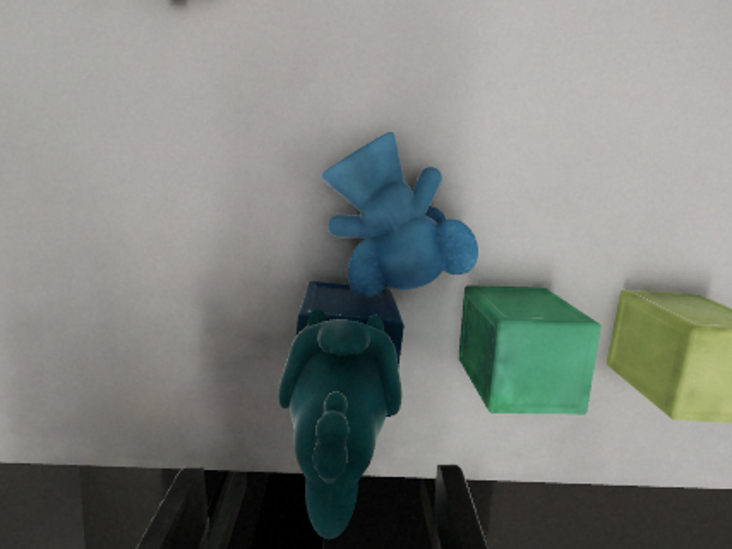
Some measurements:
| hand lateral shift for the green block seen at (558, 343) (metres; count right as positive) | 0.12 |
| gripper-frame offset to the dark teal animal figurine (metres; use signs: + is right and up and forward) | [0.00, 0.01, 0.02] |
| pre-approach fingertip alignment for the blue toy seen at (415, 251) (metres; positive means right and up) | [0.04, 0.05] |
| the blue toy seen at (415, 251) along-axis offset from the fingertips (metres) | 0.09 |
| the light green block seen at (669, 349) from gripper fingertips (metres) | 0.20 |
